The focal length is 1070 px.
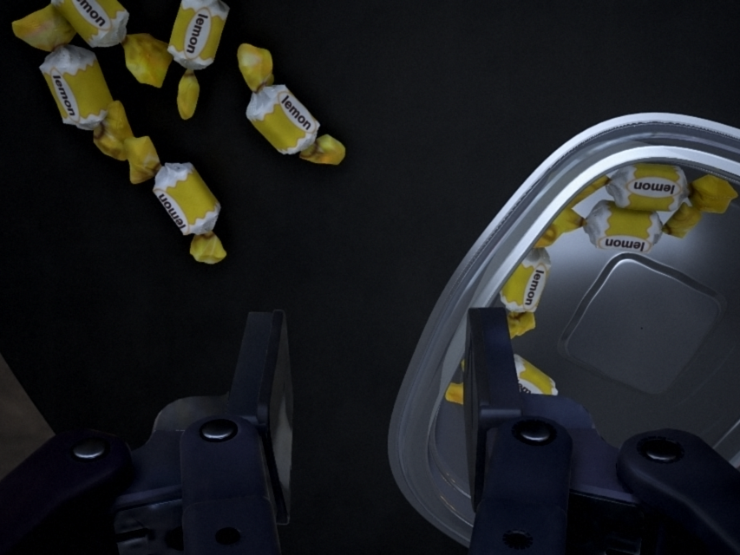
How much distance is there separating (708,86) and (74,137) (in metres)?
0.217

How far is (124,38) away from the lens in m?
0.346

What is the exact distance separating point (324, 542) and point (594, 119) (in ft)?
0.674

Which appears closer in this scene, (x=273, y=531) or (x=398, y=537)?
(x=273, y=531)

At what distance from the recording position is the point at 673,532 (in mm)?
158

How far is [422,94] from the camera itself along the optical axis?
0.363m

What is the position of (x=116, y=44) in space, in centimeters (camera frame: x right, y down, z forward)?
(-8.4, -7.7, 35.5)

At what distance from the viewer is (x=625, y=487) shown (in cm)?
15.9

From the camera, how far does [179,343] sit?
0.404 metres

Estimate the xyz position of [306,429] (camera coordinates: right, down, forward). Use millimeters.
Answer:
(-25, 60, 421)

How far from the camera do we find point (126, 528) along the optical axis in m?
0.158

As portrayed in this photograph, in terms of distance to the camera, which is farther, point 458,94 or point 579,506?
point 458,94

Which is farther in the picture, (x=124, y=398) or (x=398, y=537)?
(x=398, y=537)

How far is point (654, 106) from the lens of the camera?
0.365 meters

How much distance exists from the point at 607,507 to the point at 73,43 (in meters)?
0.263

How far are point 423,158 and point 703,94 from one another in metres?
0.098

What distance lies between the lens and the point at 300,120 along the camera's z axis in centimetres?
35.5
